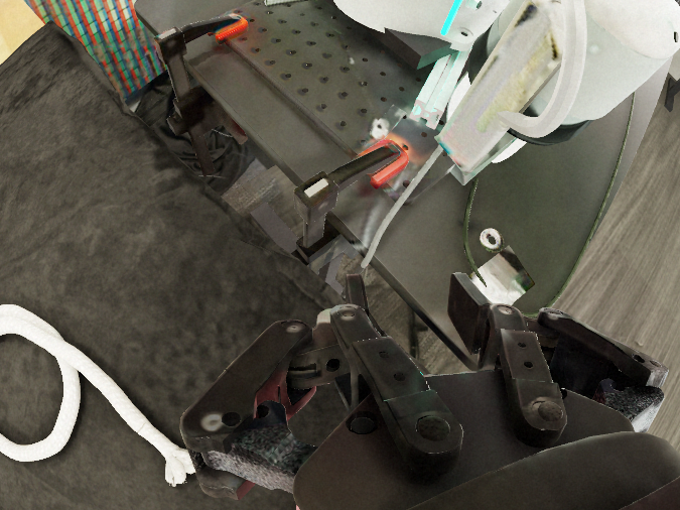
The distance from the camera to the white rope at column 16, row 319 is 21 centimeters.
Pixel column 313, row 186 lies at roughly 24 centimeters from the camera.
Measured from the camera, pixel column 484, row 143 is 20 centimeters away.
